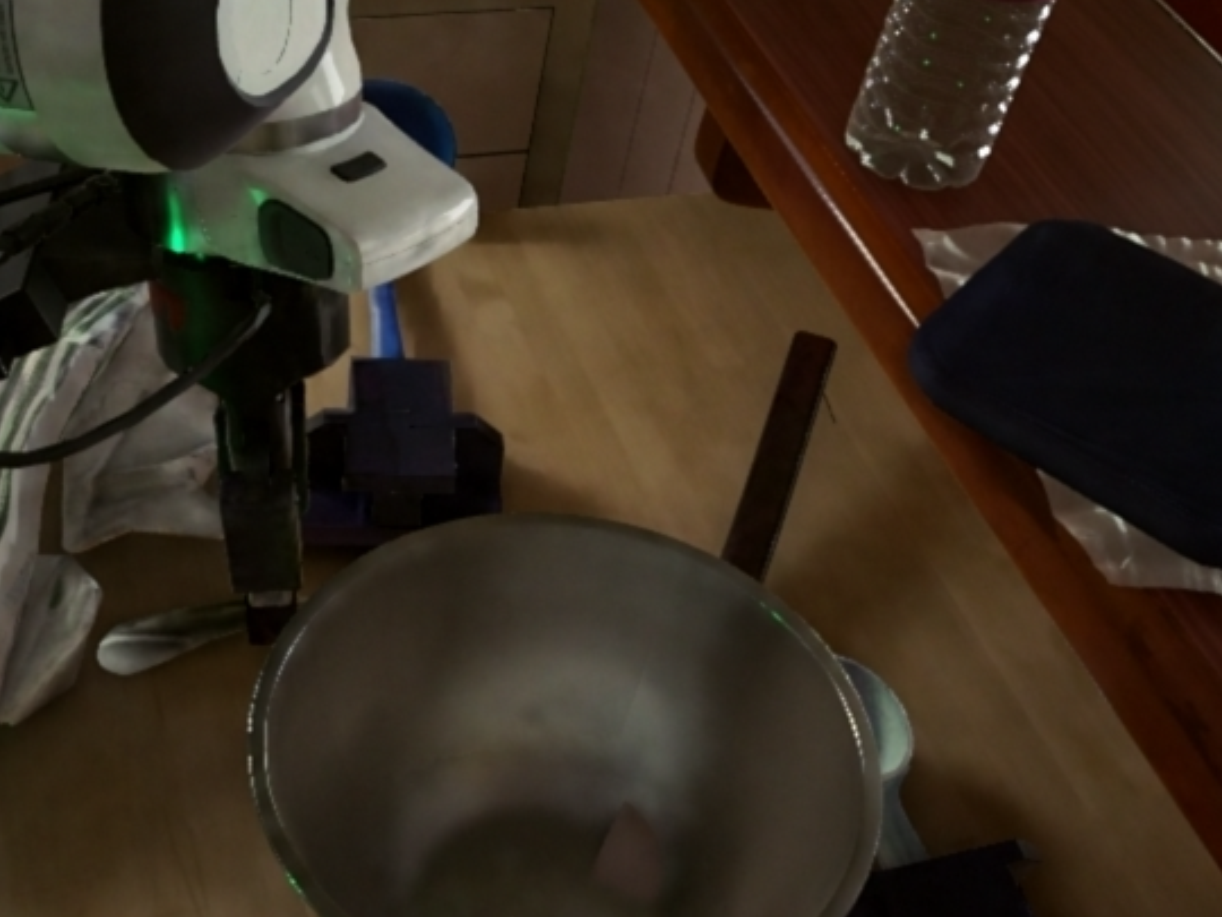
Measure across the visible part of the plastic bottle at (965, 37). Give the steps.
Actual span: about 6.2 cm
Edge pixels: (892, 6), (1027, 64)
Apparent span = sqrt((1027 - 892)^2 + (64 - 6)^2) = 147 px
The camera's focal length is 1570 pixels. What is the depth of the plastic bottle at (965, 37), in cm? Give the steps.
Distance from the camera = focal length * actual span / apparent span = 1570 * 6.2 / 147 = 66.2 cm
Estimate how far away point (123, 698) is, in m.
0.663
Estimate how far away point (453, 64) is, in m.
1.337
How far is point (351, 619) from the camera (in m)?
0.587
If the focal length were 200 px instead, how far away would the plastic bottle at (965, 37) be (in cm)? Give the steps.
Distance from the camera = focal length * actual span / apparent span = 200 * 6.2 / 147 = 8.4 cm
